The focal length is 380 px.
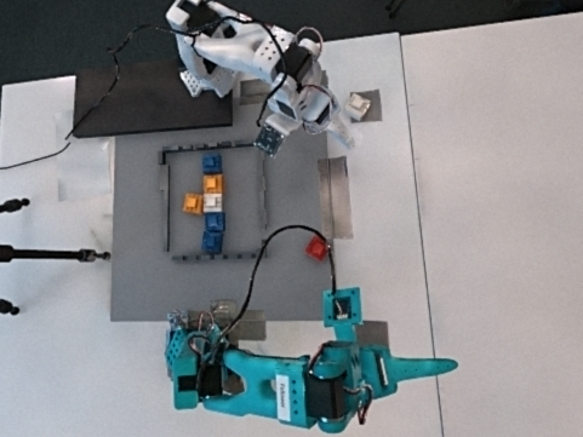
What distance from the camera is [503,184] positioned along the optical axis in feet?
2.135

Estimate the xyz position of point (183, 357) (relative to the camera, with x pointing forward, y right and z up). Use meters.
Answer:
(0.387, -0.117, -0.144)

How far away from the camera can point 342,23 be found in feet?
4.838

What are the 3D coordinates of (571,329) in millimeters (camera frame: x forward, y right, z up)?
(622, 400, -163)

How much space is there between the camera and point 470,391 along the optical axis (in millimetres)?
618

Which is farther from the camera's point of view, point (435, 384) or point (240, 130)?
point (240, 130)

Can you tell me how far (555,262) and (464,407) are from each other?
259mm

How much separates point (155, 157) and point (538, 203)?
64.3 centimetres

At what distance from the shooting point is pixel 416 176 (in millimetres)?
659

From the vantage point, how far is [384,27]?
146.4cm

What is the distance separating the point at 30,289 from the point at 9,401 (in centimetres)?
20.3

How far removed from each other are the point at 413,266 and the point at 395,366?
269mm

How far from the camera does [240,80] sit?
2.281ft

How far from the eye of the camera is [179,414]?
0.632m

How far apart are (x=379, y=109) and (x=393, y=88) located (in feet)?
0.141

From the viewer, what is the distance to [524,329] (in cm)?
62.5

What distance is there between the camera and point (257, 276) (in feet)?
2.130

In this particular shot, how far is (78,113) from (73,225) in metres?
0.219

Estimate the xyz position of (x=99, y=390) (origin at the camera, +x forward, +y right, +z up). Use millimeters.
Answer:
(642, -346, -304)

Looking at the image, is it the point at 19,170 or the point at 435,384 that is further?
the point at 19,170
